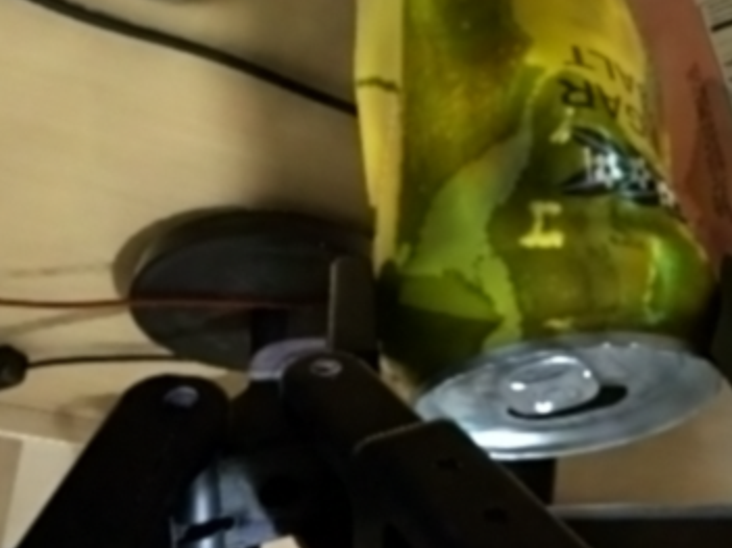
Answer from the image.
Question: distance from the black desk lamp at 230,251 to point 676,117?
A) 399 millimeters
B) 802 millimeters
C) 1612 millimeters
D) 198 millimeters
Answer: D) 198 millimeters

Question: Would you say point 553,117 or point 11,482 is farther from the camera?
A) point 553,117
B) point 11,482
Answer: B) point 11,482

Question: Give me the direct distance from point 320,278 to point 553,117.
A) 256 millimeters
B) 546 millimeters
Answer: A) 256 millimeters

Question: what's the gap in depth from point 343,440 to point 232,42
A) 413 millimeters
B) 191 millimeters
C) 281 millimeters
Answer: B) 191 millimeters

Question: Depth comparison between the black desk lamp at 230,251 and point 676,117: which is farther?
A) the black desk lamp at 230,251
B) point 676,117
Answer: A) the black desk lamp at 230,251

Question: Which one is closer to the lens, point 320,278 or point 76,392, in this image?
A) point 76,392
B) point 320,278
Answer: B) point 320,278

